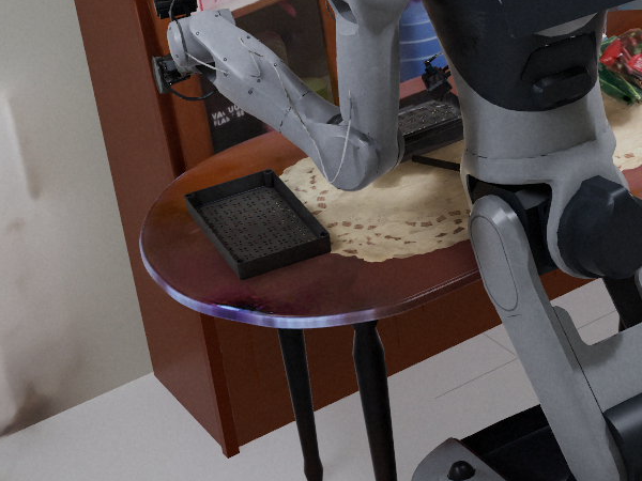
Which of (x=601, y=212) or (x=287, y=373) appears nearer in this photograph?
(x=601, y=212)

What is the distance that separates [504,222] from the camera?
2.898m

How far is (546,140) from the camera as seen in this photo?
9.336 ft

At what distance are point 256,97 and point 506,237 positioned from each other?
43.5cm

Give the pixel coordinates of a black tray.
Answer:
[271, 262]

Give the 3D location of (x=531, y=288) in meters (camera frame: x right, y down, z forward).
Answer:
(0.321, 0.073, 2.907)

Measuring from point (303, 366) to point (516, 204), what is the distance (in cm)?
84.4

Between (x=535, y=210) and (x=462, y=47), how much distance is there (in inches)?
10.83

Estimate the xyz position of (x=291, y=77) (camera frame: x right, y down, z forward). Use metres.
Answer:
(-0.045, -0.247, 2.903)

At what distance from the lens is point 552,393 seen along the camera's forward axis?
2.947 metres

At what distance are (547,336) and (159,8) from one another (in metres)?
0.827

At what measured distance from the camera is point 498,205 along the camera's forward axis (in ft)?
9.550

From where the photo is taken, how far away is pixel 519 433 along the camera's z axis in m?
3.436

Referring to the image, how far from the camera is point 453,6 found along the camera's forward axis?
2771 millimetres

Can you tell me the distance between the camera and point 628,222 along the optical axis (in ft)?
9.234

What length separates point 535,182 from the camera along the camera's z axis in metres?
2.857
